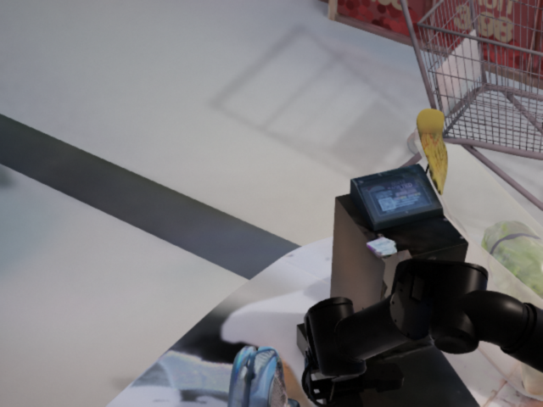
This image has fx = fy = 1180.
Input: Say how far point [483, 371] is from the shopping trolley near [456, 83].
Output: 1.59 meters
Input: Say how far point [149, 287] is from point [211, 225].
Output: 0.37 meters
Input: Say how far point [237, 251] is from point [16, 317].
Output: 0.76 meters
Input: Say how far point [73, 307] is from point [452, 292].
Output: 2.17 meters
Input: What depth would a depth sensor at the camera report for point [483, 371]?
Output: 2.46 meters
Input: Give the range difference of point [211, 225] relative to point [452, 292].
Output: 2.31 meters
